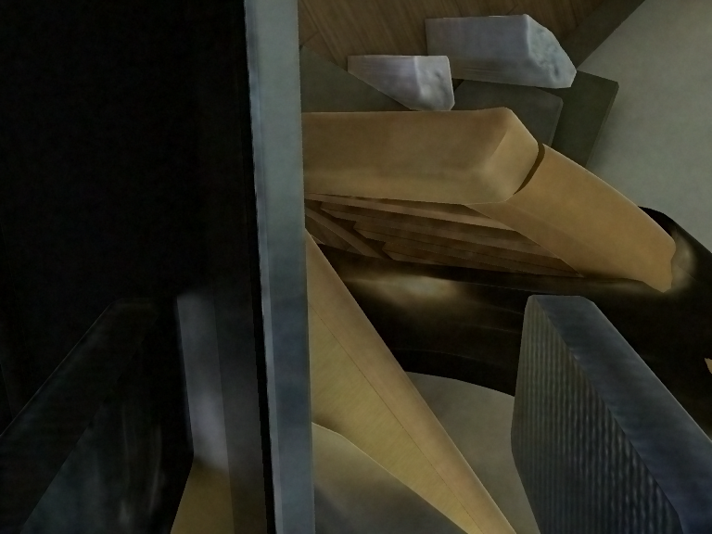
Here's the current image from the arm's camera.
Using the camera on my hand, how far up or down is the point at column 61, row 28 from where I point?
up: 4 cm
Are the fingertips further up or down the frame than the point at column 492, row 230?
down
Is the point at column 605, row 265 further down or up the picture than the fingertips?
up
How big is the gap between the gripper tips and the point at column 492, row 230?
around 38 cm
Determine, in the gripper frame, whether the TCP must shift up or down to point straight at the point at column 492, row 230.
down
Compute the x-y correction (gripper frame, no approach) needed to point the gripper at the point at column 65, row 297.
left: 6 cm / down: 2 cm
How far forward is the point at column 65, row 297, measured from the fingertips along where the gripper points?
around 6 cm
